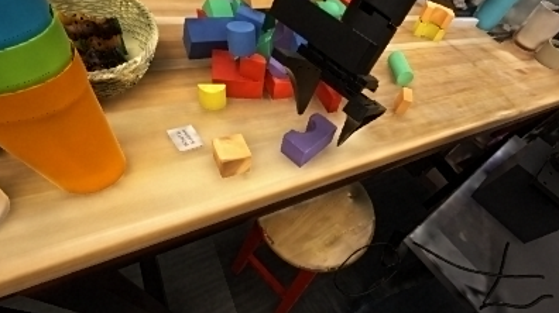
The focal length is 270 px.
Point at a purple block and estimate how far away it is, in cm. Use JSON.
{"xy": [295, 148], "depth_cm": 35.7}
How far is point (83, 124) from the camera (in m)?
0.227
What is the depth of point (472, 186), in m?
0.638
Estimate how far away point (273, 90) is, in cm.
43.2
